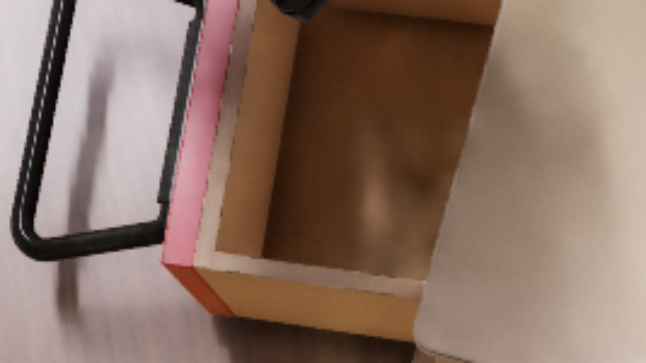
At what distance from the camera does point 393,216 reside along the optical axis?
0.60m

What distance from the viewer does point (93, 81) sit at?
623mm

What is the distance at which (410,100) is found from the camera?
605mm

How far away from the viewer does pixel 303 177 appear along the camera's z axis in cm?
60.3

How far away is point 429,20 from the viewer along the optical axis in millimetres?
611

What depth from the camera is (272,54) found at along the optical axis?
1.858 ft

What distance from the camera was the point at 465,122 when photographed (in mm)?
602

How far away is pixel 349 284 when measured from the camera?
1.662ft

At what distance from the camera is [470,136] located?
499mm
